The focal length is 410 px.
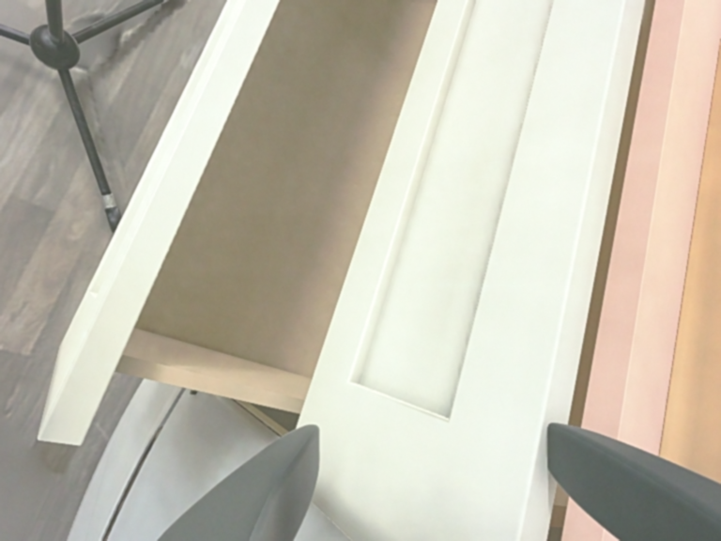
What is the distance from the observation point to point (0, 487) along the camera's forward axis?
699mm

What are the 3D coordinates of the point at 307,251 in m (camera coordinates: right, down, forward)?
(-0.076, -0.028, 0.583)

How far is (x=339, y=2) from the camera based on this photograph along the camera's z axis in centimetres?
62.0

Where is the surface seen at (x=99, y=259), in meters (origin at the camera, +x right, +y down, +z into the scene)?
(-0.506, -0.021, 0.784)

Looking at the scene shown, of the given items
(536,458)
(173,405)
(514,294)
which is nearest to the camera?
(536,458)

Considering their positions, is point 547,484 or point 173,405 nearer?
point 547,484

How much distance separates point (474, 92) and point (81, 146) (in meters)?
0.80

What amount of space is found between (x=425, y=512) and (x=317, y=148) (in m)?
0.52

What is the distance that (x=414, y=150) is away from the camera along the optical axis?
0.27m

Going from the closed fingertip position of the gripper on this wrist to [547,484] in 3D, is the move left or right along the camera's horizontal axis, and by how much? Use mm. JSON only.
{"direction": "right", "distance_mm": 40}

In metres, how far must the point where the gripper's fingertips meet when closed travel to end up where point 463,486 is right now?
0.03

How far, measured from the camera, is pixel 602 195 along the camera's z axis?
16.8 centimetres

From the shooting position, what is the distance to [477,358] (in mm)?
171

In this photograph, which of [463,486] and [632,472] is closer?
[632,472]

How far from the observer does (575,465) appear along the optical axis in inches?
4.95

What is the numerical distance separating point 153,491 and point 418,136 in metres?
0.48

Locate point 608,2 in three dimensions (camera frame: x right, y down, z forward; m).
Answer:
(0.116, -0.126, 0.190)

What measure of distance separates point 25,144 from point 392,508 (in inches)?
34.84

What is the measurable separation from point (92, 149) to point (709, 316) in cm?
88.3

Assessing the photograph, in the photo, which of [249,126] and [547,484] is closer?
[547,484]

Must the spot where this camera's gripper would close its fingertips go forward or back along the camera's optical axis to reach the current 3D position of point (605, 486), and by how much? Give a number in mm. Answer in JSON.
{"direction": "back", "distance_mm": 31}

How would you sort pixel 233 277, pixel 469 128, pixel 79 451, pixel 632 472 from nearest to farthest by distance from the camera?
pixel 632 472 → pixel 469 128 → pixel 233 277 → pixel 79 451

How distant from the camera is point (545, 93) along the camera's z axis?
199 millimetres

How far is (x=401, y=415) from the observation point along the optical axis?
0.629ft

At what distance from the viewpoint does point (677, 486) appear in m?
0.10

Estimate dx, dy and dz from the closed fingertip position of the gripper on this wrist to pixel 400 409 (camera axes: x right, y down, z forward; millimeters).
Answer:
(-6, 5, 49)

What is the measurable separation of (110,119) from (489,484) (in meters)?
0.92
